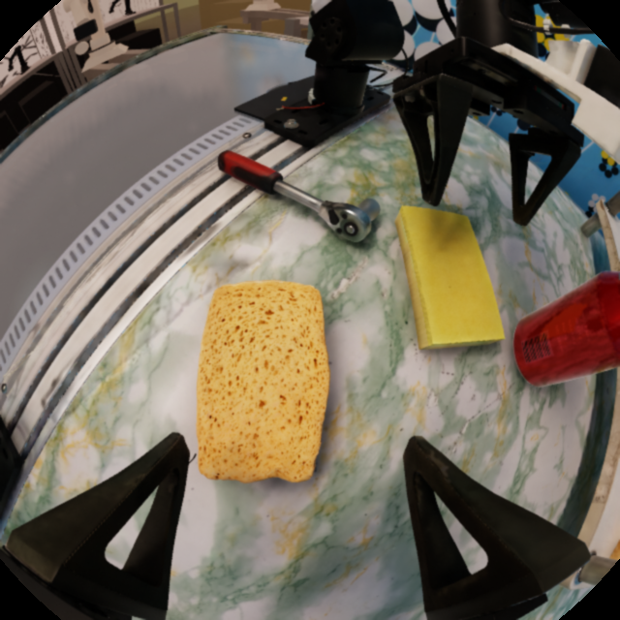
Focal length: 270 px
From the camera's viewpoint, the closer of the red soda can at 577,316 and the ratchet wrench at 255,176 is the red soda can.
As far as I can tell, pixel 479,463 is 154 millimeters from the camera.
Measured from the camera, pixel 146,392 is 154 millimeters away.
Relative to the camera, pixel 487,459 sits at a depth of 155 millimeters.
The camera is separated from pixel 462,352 by 184 millimeters.
Measured from the camera, the farther of pixel 297,416 and pixel 524,328 is pixel 524,328.
From the red soda can at 577,316 to pixel 146,392 it is 288 millimeters.
Relative to the camera, pixel 223,414 sits at a depth of 127 millimeters.
